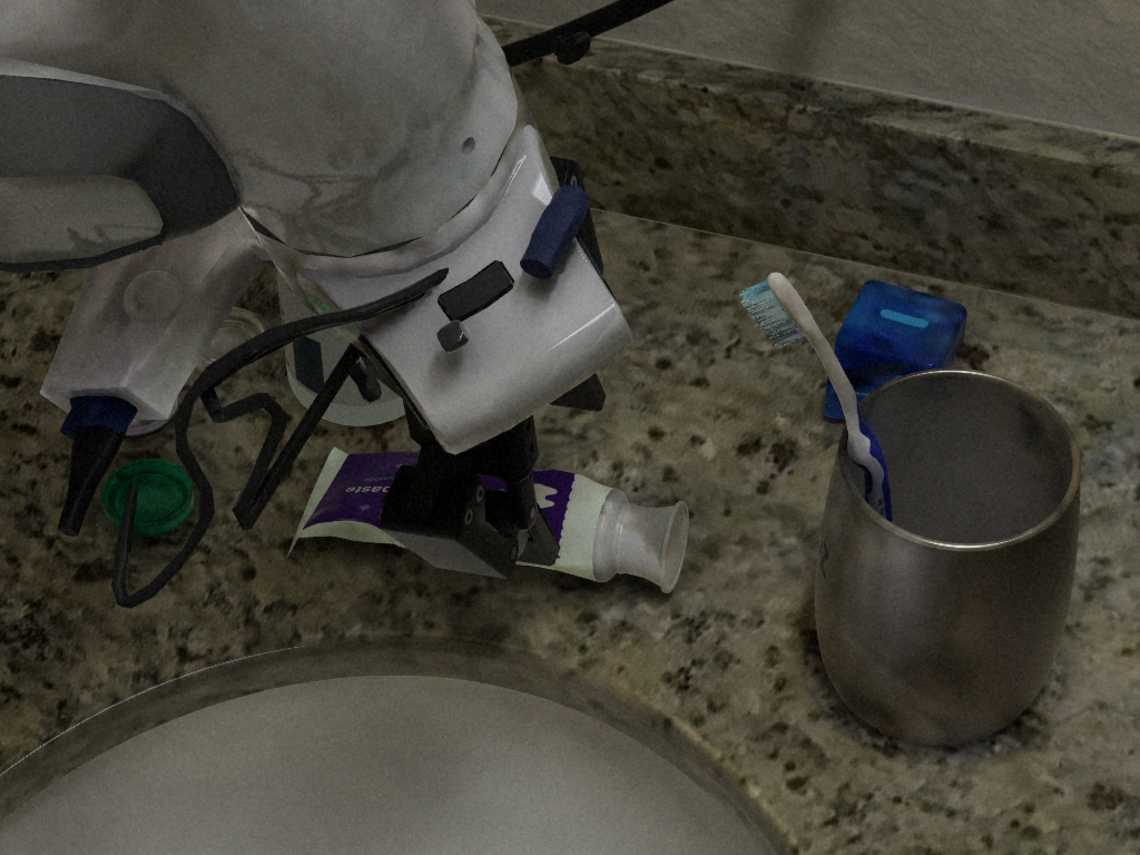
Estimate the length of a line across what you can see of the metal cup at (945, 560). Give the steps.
Actual size ~ 12.8 cm
Endpoints: (923, 743), (970, 369)
Size in the image = sqrt((970 - 923)**2 + (743 - 369)**2) = 377 px
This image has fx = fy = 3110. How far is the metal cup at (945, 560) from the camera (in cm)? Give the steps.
Depth = focal length * actual size / size in the image = 3110 * 12.8 / 377 = 105.6 cm
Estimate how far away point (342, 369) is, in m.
0.91
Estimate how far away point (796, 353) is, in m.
1.19
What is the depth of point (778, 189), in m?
1.21
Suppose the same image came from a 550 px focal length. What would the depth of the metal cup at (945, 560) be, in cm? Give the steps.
Depth = focal length * actual size / size in the image = 550 * 12.8 / 377 = 18.7 cm
